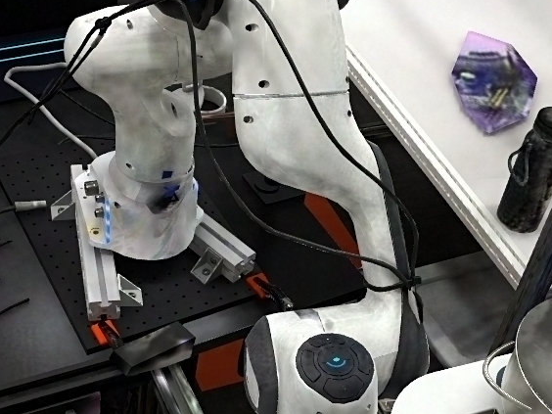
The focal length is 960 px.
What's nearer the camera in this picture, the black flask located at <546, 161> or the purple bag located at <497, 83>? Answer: The black flask
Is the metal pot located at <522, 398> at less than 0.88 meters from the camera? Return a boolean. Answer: True
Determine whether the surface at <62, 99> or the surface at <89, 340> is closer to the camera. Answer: The surface at <89, 340>
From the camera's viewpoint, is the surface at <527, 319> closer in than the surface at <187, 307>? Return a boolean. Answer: True
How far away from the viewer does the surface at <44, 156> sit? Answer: 1.65 meters
